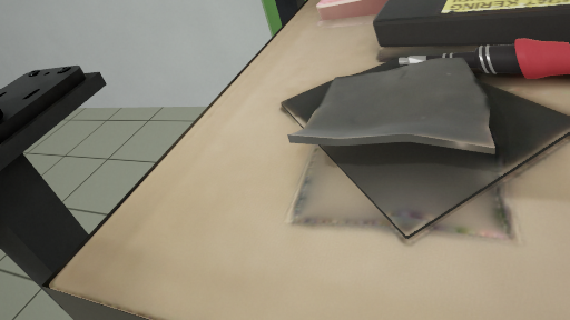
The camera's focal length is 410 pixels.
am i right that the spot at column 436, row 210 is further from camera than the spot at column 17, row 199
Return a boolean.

false

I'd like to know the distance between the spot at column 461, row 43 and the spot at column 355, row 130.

approximately 11.1 cm

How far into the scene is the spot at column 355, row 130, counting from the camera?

approximately 17.4 cm

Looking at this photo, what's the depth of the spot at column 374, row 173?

approximately 17.0 cm

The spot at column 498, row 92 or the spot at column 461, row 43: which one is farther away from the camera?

the spot at column 461, row 43

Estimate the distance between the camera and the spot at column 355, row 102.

approximately 19.6 cm

